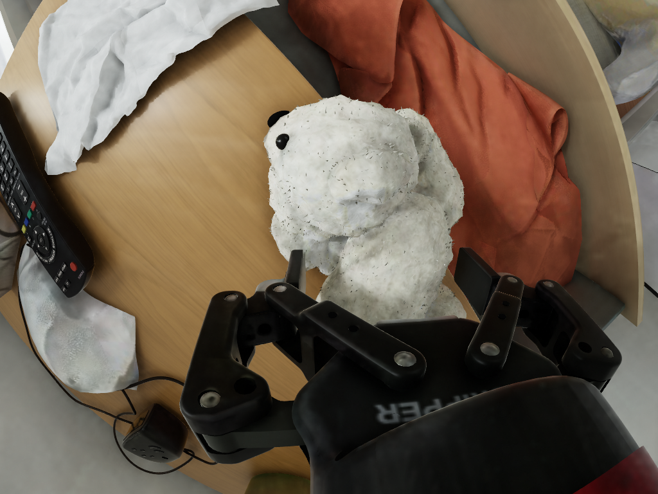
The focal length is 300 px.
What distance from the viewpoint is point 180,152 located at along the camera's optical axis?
167mm

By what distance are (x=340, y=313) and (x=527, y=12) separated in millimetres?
356

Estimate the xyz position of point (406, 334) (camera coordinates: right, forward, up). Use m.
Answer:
(0.025, 0.090, -0.028)

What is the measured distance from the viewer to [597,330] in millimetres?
75

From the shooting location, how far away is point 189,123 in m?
0.161

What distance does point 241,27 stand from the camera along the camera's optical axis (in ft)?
0.456

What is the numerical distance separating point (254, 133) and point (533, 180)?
356 mm

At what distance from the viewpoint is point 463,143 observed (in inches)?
12.24

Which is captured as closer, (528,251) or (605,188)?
(605,188)

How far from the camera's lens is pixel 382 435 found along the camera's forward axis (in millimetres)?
42

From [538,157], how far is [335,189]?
0.354m

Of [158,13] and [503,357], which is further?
[158,13]

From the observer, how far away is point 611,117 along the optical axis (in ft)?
0.616

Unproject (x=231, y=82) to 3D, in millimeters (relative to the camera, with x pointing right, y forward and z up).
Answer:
(-59, 152, 99)

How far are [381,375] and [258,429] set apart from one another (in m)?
0.034

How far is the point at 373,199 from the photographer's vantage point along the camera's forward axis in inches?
4.24

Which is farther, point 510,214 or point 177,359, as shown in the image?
point 510,214

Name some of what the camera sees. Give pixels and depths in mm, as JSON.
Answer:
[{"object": "black remote control", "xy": [19, 184], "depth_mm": 141}, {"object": "white plush dog", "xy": [342, 209], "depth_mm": 117}, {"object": "crumpled white paper towel", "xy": [91, 350], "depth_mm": 191}]
